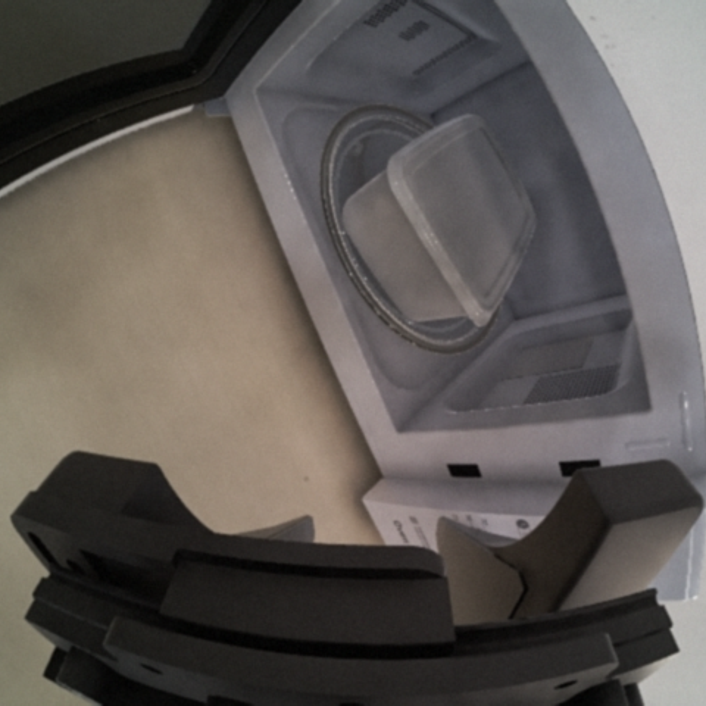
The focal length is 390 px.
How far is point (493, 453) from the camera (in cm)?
23.1
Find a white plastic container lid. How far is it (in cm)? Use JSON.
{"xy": [449, 190], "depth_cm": 25.8}
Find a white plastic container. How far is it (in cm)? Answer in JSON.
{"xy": [430, 296], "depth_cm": 27.1}
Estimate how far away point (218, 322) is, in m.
0.25
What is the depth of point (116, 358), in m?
0.20
